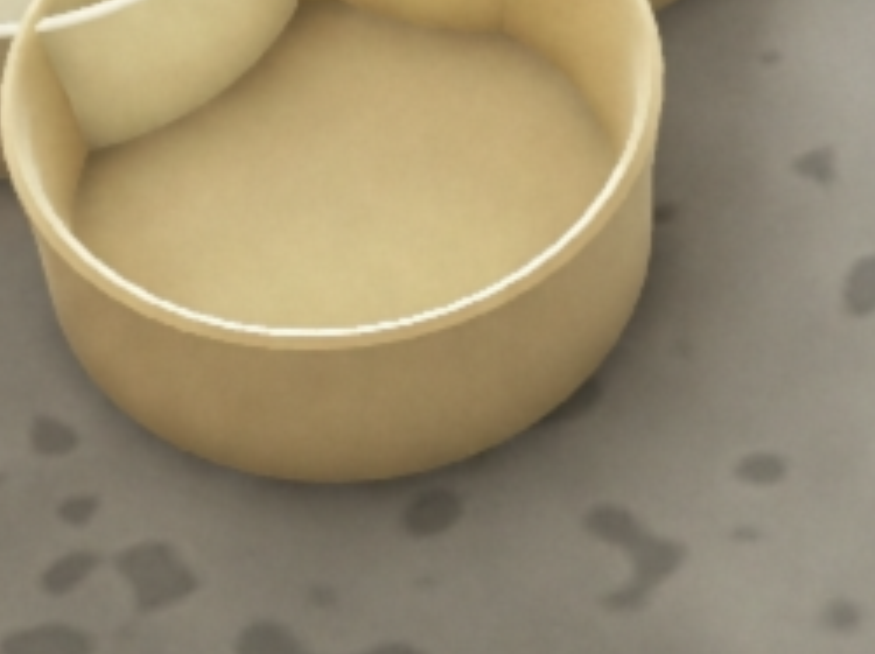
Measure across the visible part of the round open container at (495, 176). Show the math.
Actual span ≈ 15.5 cm
Edge pixels: (7, 160), (653, 160)
Span in pixels = 653 - 7 = 646 px
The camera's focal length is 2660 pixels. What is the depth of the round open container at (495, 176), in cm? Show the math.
Distance = focal length * actual span / span in pixels = 2660 * 15.5 / 646 = 63.8 cm
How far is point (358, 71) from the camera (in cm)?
72.5
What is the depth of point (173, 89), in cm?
71.3
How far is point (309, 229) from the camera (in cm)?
69.4
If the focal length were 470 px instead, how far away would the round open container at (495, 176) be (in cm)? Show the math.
Distance = focal length * actual span / span in pixels = 470 * 15.5 / 646 = 11.3 cm
